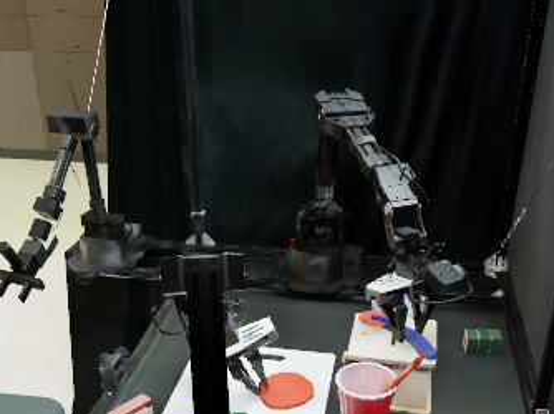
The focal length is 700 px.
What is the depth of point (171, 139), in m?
1.72
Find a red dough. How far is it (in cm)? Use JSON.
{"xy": [281, 386], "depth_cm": 124.6}
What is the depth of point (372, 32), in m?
1.51
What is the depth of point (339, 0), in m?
1.49
